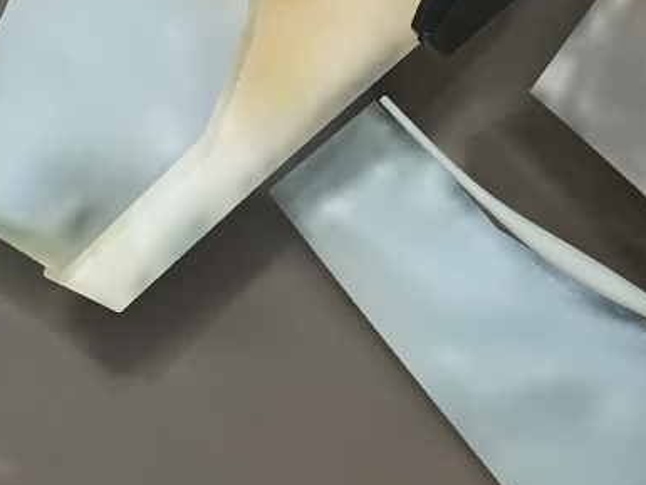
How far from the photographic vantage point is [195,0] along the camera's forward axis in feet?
1.556

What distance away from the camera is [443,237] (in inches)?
18.50

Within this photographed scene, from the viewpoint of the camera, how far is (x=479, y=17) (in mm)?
463

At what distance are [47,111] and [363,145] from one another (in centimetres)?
4.2

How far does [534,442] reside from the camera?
1.506ft

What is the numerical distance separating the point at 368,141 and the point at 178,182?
2.7cm

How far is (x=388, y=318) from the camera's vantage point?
466 millimetres

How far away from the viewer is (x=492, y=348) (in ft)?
1.523

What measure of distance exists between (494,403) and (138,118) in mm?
59

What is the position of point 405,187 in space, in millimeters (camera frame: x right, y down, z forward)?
(11, -7, 473)

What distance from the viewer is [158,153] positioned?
0.464 metres

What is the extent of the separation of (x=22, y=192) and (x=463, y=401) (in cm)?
6.3

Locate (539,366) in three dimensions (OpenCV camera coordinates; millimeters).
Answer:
(28, 16, 463)

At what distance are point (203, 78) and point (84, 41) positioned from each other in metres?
0.017

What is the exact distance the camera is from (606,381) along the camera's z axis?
46.2 cm

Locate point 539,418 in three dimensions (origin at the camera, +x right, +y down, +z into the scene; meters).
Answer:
(0.028, 0.023, 0.460)

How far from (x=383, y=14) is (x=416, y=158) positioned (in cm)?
2.1

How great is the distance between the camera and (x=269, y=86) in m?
0.473
